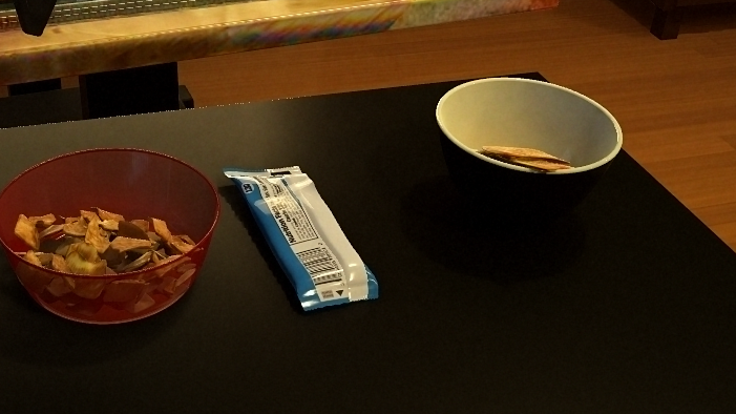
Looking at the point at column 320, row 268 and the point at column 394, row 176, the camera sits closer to the point at column 320, row 268.
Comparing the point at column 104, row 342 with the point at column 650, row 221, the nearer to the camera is the point at column 104, row 342.
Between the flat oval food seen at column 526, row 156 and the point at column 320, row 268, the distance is 5.3 in.
